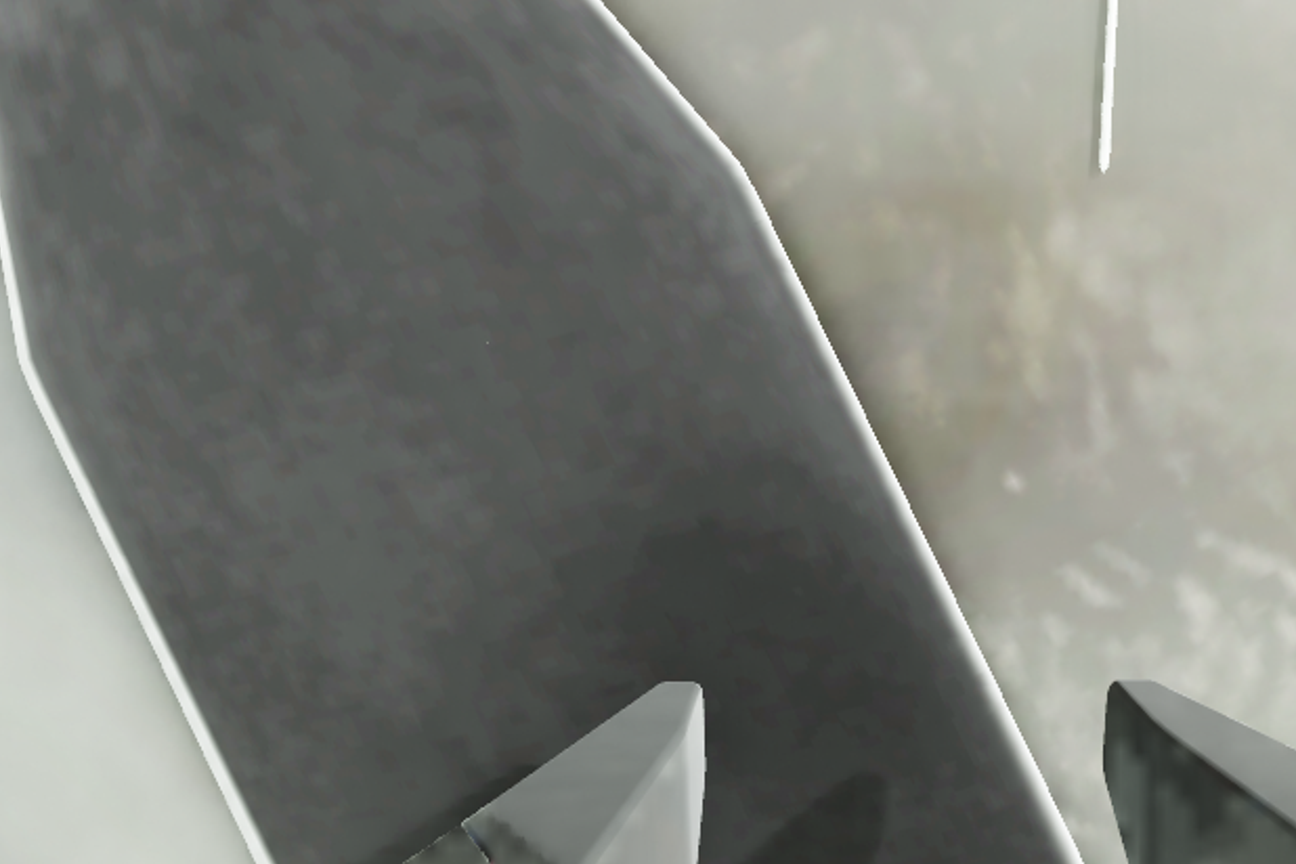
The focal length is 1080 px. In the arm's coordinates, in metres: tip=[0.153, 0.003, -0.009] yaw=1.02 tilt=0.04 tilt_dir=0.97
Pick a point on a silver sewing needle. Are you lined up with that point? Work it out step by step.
Silver sewing needle: pixel (1110, 45)
Spot straight below the gripper: (877, 627)
Error right in the picture ≈ 0.025 m
Error up in the picture ≈ 0.067 m
Picture right, in the arm's axes = (cos(yaw), sin(yaw)) = (cos(1.02), sin(1.02)) = (0.523, 0.852)
Picture up, in the arm's axes = (-sin(yaw), cos(yaw)) = (-0.852, 0.523)
Move = error right × picture right + error up × picture up = 0.025 × (0.523, 0.852) + 0.067 × (-0.852, 0.523) = (-0.044, 0.056) m
Goal = tip + move = (0.153, 0.003) + (-0.044, 0.056) = (0.109, 0.059) m
Length of the move = √((-0.044)² + 0.056²) = 0.071 m
Lined up (within 0.02 m)? 0.071 ≥ 0.02, so no
